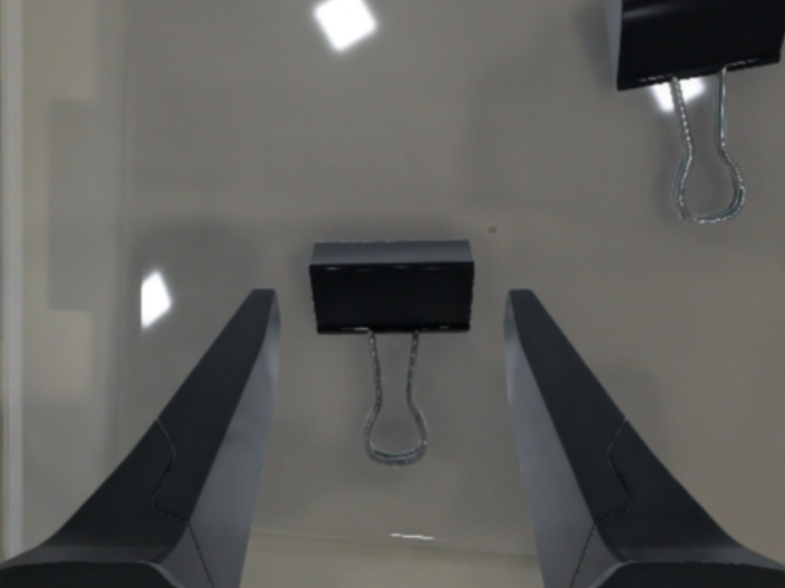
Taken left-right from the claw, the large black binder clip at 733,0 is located 62 millimetres to the right.
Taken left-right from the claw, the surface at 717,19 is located 60 millimetres to the right.
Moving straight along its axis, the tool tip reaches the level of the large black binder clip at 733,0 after 38 millimetres.
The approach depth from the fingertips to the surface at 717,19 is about 38 millimetres.
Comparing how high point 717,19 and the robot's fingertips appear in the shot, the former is higher.
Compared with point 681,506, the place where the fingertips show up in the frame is higher.
